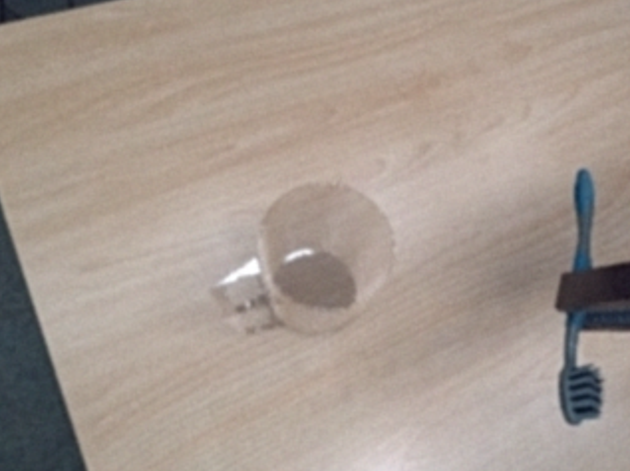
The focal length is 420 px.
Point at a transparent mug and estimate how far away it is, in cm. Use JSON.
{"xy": [301, 261], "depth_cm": 32.7}
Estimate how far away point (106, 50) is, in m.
0.36
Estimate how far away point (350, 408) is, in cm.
30.4
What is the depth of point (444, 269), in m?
0.35
